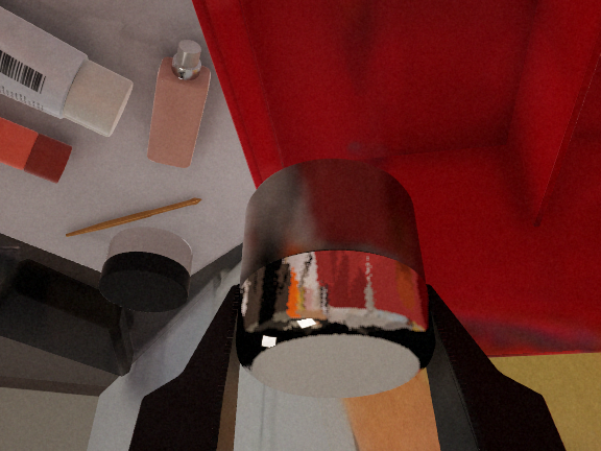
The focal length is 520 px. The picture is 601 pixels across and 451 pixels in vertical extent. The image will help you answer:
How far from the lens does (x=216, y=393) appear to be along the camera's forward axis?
85mm

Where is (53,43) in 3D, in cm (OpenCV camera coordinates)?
(-14.8, -10.9, 31.1)

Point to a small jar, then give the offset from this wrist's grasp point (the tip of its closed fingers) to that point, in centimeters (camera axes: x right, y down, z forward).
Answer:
(318, 190), offset (-0.3, -2.2, -1.3)

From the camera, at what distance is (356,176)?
10.7cm

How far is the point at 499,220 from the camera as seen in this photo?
0.181 metres

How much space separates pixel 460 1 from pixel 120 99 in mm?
234

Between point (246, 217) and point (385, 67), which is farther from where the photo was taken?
point (385, 67)

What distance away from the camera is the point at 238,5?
0.152 m

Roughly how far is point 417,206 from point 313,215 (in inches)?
3.84

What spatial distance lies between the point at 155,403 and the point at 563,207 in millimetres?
153

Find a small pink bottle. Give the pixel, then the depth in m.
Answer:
(174, 118), 0.353 m

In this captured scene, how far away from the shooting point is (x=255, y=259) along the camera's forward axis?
0.104 metres

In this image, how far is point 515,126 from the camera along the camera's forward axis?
0.612 ft

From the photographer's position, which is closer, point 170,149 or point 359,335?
point 359,335

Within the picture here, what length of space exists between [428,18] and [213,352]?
120 millimetres

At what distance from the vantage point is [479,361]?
0.092m

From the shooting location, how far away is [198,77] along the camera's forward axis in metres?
0.338

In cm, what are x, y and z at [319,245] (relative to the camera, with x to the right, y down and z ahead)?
(0.4, 0.4, 9.7)

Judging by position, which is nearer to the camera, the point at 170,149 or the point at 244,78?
the point at 244,78
